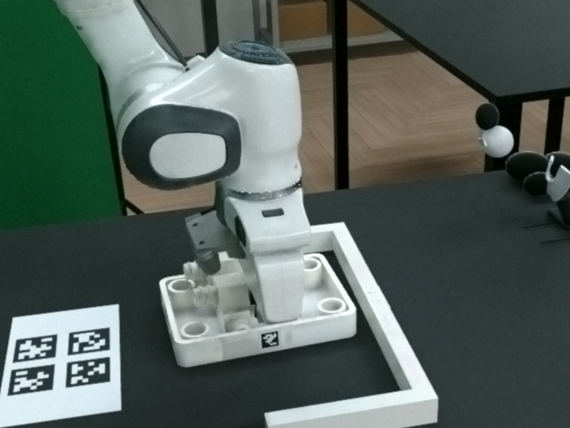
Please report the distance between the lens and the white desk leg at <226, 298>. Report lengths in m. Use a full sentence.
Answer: Along the camera's viewing axis, the white desk leg at <226, 298> is 1.024 metres out.
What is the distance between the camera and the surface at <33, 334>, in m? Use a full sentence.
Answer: The estimated depth of the surface at <33, 334> from the camera is 1.070 metres.
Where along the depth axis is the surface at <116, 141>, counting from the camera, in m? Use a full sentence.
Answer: In this image, the depth of the surface at <116, 141> is roughly 2.348 metres.
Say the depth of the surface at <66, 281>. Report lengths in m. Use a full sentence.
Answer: The distance between the lens and the surface at <66, 281> is 1.177 metres.
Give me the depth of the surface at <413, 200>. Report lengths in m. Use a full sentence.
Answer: Along the camera's viewing axis, the surface at <413, 200> is 1.350 metres out.
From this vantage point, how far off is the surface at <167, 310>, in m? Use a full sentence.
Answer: In this image, the depth of the surface at <167, 310> is roughly 1.045 metres.
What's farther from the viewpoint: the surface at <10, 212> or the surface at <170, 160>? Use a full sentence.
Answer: Of the surface at <10, 212> and the surface at <170, 160>, the one with the larger depth is the surface at <10, 212>.
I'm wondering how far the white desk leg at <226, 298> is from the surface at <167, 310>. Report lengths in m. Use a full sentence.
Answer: The distance of the surface at <167, 310> from the white desk leg at <226, 298> is about 0.074 metres.
